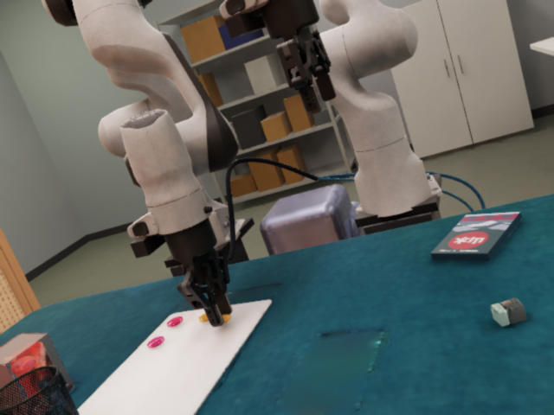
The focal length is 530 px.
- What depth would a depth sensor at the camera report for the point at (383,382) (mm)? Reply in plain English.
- Depth: 591 mm.
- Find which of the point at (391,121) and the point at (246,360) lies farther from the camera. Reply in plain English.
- My answer is the point at (391,121).
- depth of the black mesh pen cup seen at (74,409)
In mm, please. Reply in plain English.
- It's about 682 mm away.
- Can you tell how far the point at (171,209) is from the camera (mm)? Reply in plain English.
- The depth is 773 mm.
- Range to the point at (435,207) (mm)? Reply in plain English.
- Somewhere near 1046 mm.
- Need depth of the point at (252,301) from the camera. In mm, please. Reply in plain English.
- I'd estimate 931 mm.
